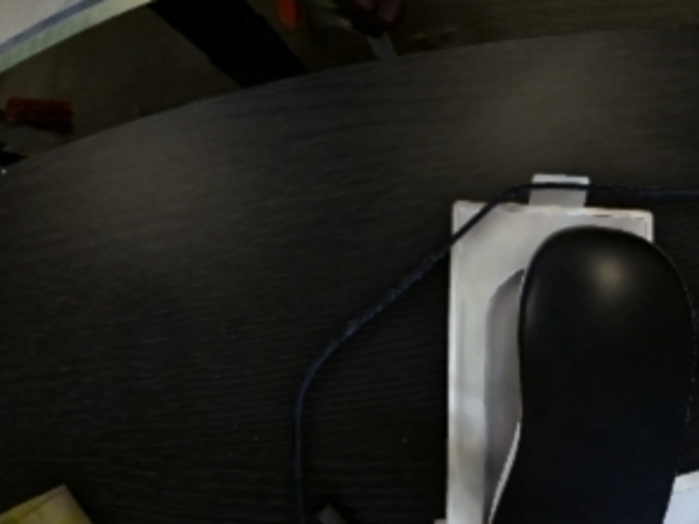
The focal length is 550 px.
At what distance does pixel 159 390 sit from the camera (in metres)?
0.295

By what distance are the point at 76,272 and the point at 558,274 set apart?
271 mm

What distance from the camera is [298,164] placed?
0.909 feet

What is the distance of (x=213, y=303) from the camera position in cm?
28.7

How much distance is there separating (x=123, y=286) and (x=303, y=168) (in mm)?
125

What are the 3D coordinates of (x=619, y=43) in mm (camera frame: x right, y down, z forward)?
(132, -113, 239)

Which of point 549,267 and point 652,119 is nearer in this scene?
point 549,267

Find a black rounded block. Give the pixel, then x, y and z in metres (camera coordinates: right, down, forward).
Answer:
(622, 336), at (0.099, 0.028, 0.183)

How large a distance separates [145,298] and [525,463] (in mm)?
216

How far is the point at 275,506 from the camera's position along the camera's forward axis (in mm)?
278

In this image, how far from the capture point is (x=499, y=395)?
9.74 inches

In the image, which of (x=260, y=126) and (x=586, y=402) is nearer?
(x=586, y=402)

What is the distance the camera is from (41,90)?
122.3cm

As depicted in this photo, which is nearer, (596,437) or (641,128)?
(596,437)

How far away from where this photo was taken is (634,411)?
180mm

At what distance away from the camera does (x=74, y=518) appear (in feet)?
0.983

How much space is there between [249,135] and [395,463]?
183 millimetres

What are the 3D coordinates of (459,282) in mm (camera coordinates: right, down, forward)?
(49, 9, 241)
